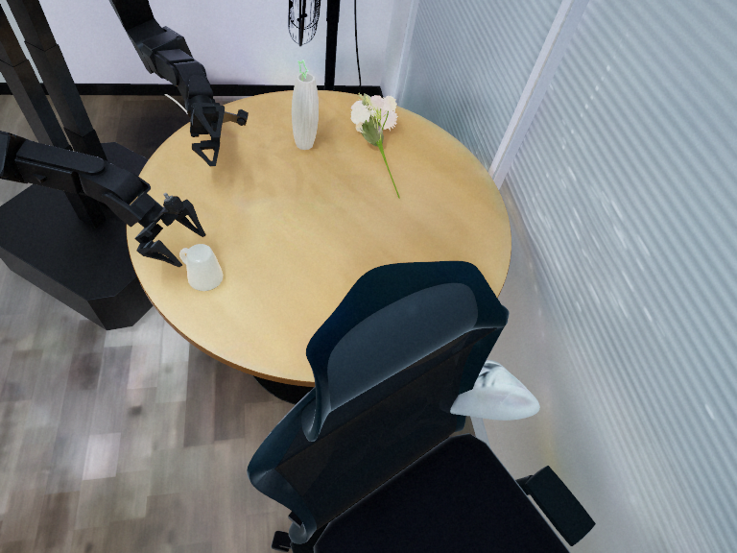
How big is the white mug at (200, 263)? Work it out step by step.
Actual size ≈ 10.8 cm
Opposite edges: (194, 244), (209, 289)
Apparent size = √((209 − 194)² + (289 − 244)²) = 47 px
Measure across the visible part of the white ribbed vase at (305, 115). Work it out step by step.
Actual size ≈ 19.8 cm
Opposite edges: (305, 78), (305, 149)
Apparent size = 149 − 78 = 71 px
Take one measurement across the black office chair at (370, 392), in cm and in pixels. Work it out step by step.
Actual size ≈ 45.1 cm
Opposite edges: (246, 470), (506, 308)
Apparent size = √((506 − 246)² + (470 − 308)²) = 306 px
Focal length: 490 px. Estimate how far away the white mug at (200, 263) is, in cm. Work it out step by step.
Depth = focal length × actual size ÷ apparent size = 490 × 10.8 ÷ 47 = 112.6 cm
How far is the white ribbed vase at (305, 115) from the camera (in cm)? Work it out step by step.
Depth = focal length × actual size ÷ apparent size = 490 × 19.8 ÷ 71 = 136.6 cm
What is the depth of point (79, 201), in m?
1.67
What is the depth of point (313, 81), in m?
1.26
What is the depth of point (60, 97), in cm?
143.4
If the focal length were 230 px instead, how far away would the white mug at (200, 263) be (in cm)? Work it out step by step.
Depth = focal length × actual size ÷ apparent size = 230 × 10.8 ÷ 47 = 52.9 cm
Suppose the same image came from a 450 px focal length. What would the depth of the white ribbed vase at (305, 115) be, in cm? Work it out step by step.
Depth = focal length × actual size ÷ apparent size = 450 × 19.8 ÷ 71 = 125.5 cm
